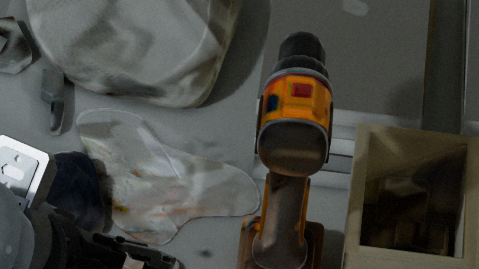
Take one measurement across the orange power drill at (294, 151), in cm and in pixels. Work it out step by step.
Real span ~ 6.0 cm
Edges: (254, 148), (328, 155)
Span in pixels = sqrt((328 - 254)**2 + (155 - 148)**2) = 74 px
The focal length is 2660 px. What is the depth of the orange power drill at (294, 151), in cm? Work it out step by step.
Distance from the camera = focal length * real span / span in pixels = 2660 * 6.0 / 74 = 215.7 cm
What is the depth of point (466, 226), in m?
2.257
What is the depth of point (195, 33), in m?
2.498
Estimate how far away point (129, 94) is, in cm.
249.5
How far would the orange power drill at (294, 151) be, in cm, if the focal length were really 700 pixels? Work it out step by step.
Distance from the camera = focal length * real span / span in pixels = 700 * 6.0 / 74 = 56.8 cm
